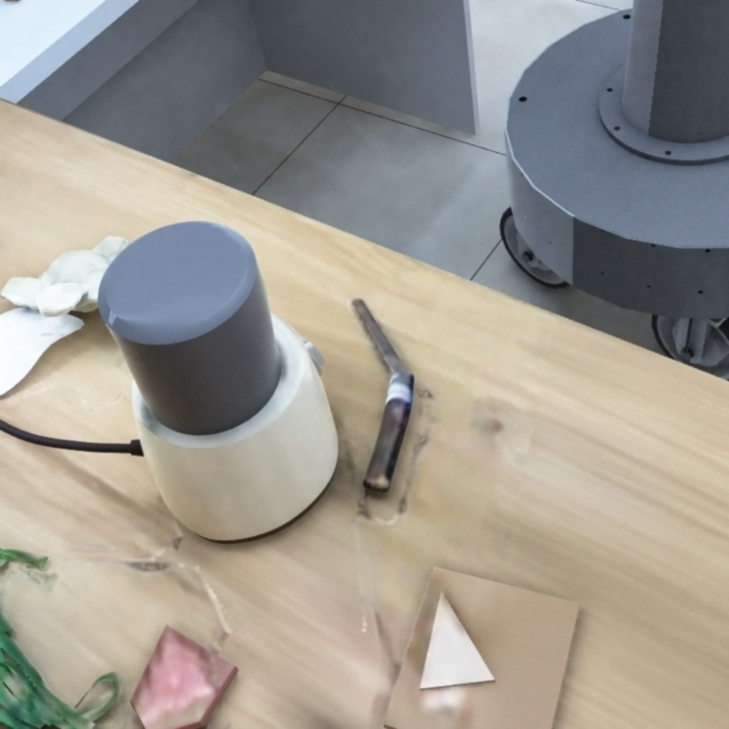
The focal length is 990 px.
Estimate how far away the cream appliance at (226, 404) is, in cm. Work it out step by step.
Physical size: about 20.1 cm
Edge pixels: (187, 221), (256, 539)
Size in pixels = sqrt((256 - 187)^2 + (539 - 221)^2) = 325 px
Depth = focal length * physical size / size in pixels = 990 * 20.1 / 325 = 61.2 cm
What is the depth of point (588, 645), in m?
0.551
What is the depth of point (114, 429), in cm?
69.4
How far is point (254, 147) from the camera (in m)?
2.053
